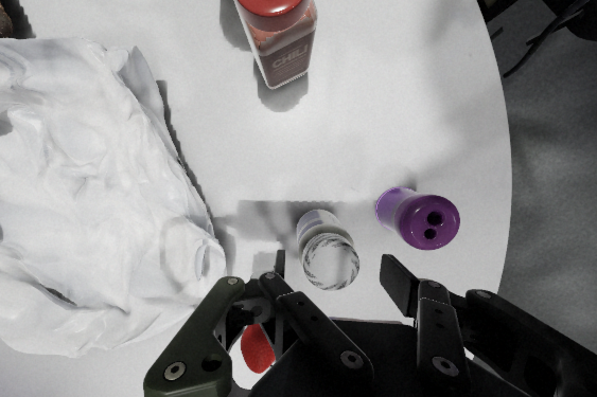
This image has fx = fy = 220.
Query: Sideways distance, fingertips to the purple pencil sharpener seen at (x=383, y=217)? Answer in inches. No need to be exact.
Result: 2 right
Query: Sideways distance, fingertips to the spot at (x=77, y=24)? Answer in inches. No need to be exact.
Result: 10 left
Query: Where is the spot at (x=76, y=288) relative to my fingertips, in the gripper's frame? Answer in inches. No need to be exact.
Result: 11 left, 3 down, 3 forward
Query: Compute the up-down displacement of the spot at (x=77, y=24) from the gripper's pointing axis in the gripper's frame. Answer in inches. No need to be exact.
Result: 8 up
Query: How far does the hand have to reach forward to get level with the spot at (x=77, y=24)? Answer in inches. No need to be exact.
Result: 3
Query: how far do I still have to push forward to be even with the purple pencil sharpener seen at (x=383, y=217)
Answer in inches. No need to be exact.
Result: 2
